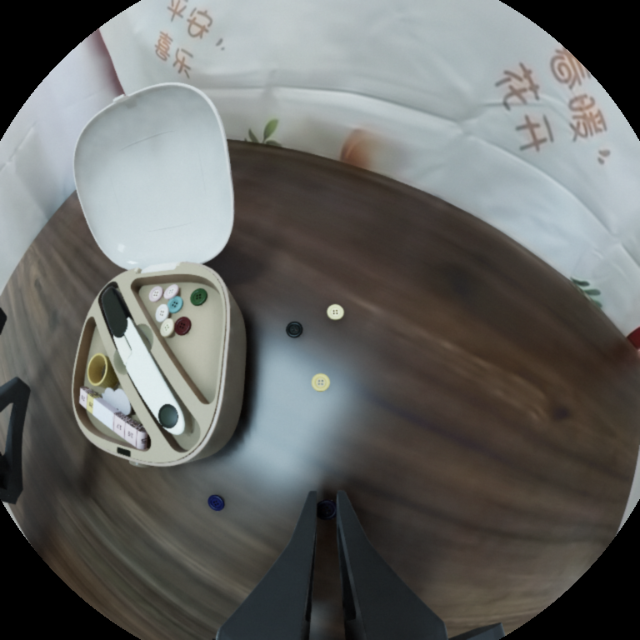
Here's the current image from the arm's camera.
Estimate the distance from the camera to the yellow ring thimble at column 97, row 361. Report lengths in inches.
=> 4.4 inches
Please tell me the depth of the white thread snips at column 147, row 379 as seen from the camera. Report lengths in inches.
=> 4.2 inches
Tell me the distance from the viewpoint to pixel column 527, row 413. Report lengths in inches.
=> 5.4 inches
What is the distance between the camera and the white scalloped disc at column 122, row 400, in inches?
=> 4.1 inches
